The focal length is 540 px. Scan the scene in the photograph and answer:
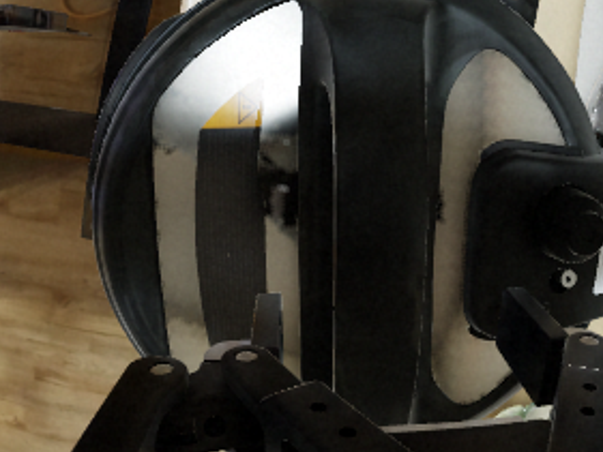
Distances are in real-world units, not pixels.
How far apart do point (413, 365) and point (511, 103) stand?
12.1 centimetres

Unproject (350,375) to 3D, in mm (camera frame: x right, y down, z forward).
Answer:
(18, 56, 197)

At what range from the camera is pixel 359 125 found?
0.178 meters

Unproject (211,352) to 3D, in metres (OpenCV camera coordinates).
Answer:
(-0.022, 0.031, 0.129)

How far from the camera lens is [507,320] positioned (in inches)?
6.15

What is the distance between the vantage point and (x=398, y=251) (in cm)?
18.1

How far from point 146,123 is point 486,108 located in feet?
0.483

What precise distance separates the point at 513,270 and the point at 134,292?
17.4cm

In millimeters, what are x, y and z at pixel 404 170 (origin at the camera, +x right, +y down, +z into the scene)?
(34, -19, 177)

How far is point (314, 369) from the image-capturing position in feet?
0.804

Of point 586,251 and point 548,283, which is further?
point 548,283

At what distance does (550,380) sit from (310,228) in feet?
0.402

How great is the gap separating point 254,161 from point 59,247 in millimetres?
1266

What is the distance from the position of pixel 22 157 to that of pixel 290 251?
1.270 meters

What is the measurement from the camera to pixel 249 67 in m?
0.219

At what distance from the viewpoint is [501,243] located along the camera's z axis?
0.731ft

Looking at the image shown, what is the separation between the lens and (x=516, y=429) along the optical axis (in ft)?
0.302

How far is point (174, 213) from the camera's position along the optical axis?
23.3 centimetres

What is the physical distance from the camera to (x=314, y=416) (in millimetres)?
89
